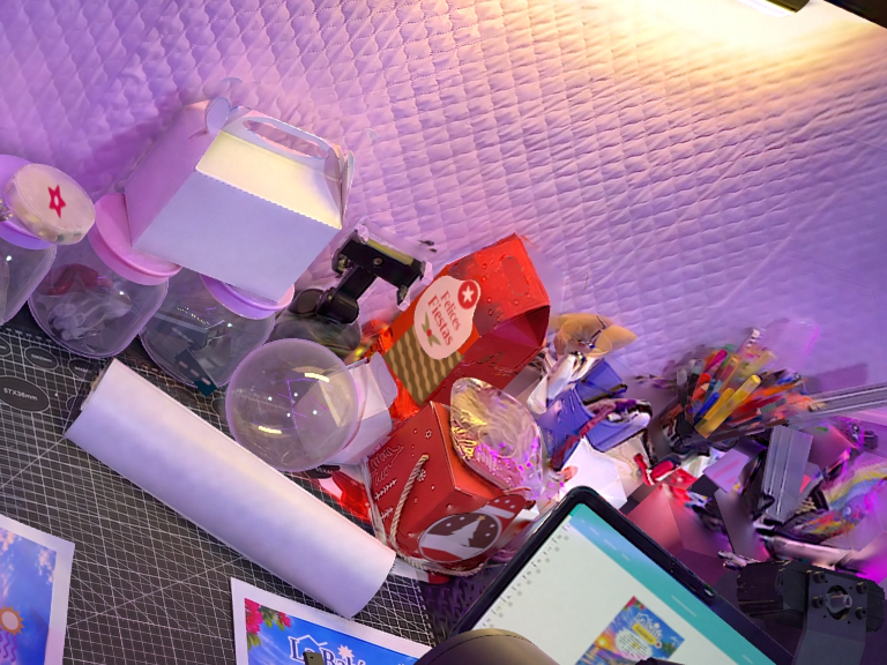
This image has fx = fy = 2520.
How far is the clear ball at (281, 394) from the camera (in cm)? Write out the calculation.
True size ≈ 11.6 cm
Edge pixels: (239, 365), (347, 441)
Apparent size = √((347 - 239)² + (441 - 365)²) = 132 px
Depth = focal length × true size / apparent size = 2520 × 11.6 / 132 = 221.5 cm
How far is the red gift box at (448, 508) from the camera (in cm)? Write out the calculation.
True size ≈ 14.0 cm
Edge pixels: (387, 442), (492, 555)
Apparent size = √((492 - 387)² + (555 - 442)²) = 154 px
Depth = focal length × true size / apparent size = 2520 × 14.0 / 154 = 229.1 cm
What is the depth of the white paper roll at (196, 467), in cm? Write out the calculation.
True size ≈ 30.3 cm
Edge pixels: (85, 394), (378, 589)
Apparent size = √((378 - 85)² + (589 - 394)²) = 352 px
Depth = focal length × true size / apparent size = 2520 × 30.3 / 352 = 216.9 cm
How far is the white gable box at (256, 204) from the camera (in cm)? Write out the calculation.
True size ≈ 17.9 cm
Edge pixels: (143, 158), (334, 236)
Apparent size = √((334 - 143)² + (236 - 158)²) = 206 px
Depth = focal length × true size / apparent size = 2520 × 17.9 / 206 = 219.0 cm
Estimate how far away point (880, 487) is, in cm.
261.4
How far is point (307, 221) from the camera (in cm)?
214.8
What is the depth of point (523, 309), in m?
2.30
